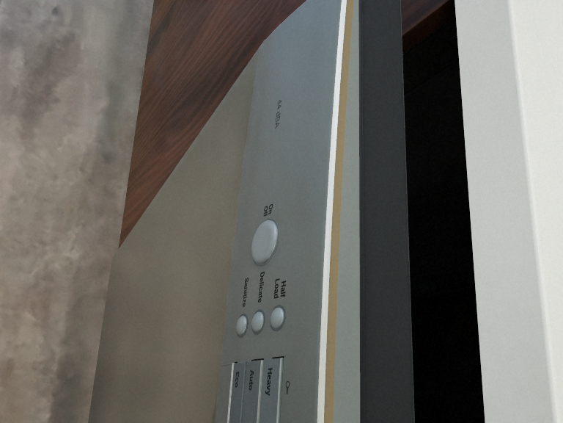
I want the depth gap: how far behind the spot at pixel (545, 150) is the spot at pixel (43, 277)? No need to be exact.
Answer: ~0.68 metres
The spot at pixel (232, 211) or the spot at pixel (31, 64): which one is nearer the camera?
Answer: the spot at pixel (232, 211)
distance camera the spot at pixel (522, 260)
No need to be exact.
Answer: ~0.26 metres
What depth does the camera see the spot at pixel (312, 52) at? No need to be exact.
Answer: ~0.31 metres
